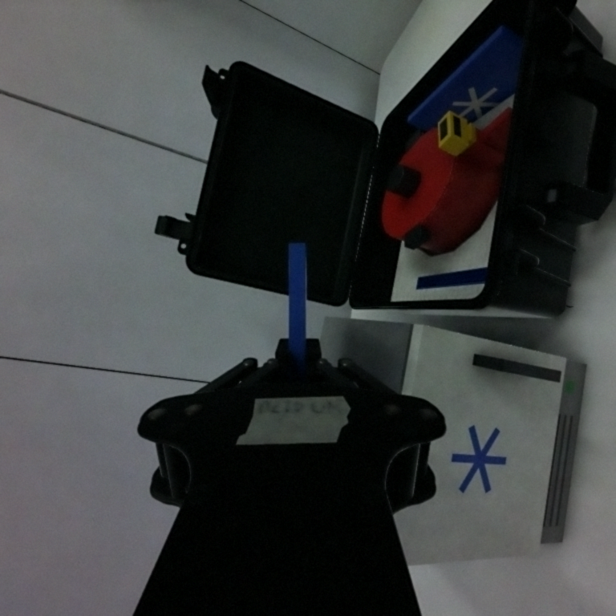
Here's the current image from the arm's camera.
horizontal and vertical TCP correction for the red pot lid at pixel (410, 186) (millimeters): right by 112, up by 102
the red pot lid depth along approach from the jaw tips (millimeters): 186
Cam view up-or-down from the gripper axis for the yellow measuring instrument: up
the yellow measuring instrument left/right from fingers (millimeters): right by 130
